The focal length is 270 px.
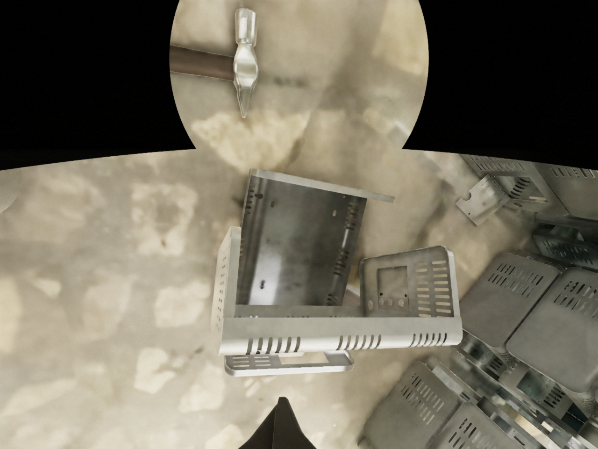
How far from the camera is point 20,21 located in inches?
0.53

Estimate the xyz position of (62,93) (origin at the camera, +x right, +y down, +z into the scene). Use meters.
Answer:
(-0.013, -0.007, 0.015)

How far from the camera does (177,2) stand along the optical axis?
0.013 meters

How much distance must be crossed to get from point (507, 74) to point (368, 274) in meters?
0.474

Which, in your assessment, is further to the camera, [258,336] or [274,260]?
[274,260]

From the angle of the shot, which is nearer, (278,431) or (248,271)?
(278,431)

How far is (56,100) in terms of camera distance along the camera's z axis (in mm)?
15

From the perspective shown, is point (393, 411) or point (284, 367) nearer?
point (284, 367)

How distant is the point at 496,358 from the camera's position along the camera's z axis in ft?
2.135

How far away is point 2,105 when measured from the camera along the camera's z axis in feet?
0.050

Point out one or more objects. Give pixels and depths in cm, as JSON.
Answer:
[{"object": "hammer", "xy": [216, 64], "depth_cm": 33.0}, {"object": "grey metal chassis", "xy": [410, 331], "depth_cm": 26.9}]

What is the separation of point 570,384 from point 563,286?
0.159 m

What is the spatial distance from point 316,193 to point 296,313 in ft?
0.629

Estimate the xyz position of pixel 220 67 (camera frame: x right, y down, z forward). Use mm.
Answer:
(-96, -194, 331)

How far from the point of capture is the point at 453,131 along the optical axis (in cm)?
1.6

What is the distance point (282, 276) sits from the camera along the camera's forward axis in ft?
1.448

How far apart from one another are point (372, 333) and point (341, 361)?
6.96 inches

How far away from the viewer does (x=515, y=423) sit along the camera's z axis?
0.424 meters
